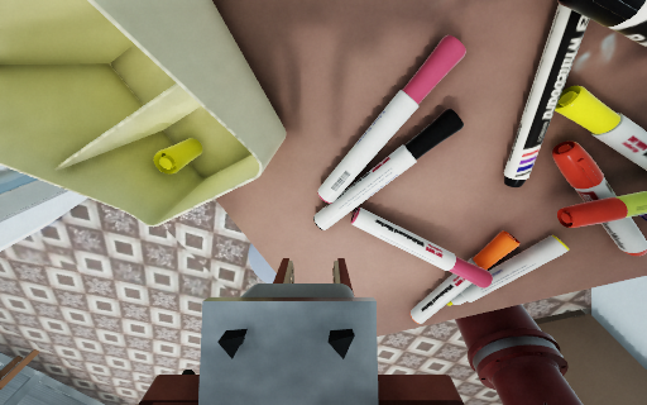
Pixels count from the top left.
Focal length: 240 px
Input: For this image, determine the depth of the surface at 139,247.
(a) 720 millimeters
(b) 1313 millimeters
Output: (b)
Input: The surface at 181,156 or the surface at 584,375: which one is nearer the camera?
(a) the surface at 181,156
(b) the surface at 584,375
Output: (a)
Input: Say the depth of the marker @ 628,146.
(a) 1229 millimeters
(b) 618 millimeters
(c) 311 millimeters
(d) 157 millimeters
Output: (d)
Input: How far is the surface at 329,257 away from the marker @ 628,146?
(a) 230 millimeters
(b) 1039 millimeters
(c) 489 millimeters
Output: (a)
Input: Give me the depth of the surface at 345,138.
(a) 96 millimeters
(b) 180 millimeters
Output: (b)
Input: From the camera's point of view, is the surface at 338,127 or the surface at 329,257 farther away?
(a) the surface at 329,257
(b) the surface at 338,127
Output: (a)
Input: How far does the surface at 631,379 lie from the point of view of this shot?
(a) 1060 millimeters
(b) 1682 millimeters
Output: (a)
